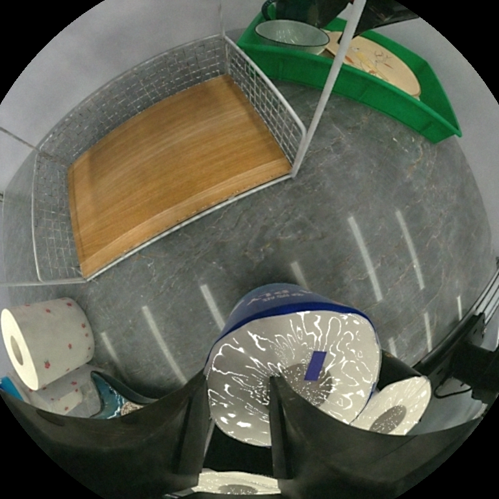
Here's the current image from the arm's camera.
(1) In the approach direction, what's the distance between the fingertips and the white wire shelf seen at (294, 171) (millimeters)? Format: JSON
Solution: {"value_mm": 144}
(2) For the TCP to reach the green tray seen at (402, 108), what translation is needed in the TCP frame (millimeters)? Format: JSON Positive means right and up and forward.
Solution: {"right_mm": 233, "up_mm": 214, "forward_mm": 193}
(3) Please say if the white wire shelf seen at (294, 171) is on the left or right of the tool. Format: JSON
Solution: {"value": "right"}
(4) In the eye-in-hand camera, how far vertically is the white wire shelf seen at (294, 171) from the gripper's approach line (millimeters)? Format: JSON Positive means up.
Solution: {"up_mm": 93}
